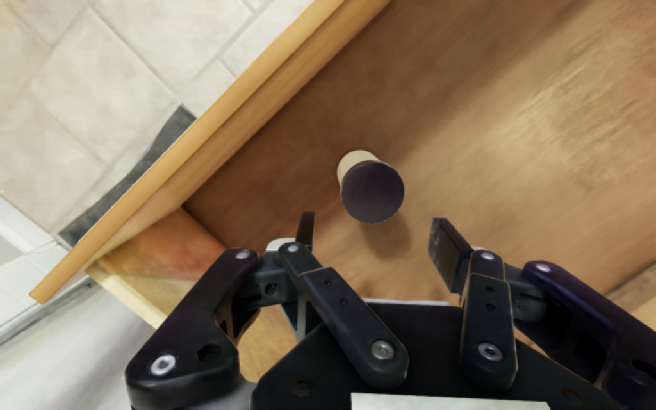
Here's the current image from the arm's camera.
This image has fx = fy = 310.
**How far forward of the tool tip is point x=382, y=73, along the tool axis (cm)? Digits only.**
14.4

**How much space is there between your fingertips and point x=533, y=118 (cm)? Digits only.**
22.4

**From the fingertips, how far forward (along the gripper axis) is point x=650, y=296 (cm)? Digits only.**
9.8

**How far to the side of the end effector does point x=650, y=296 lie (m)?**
right 0.298

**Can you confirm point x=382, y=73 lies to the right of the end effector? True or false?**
True

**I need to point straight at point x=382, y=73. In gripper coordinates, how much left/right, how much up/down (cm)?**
right 2.4, up 8.1

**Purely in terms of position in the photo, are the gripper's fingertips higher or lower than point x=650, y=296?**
Higher

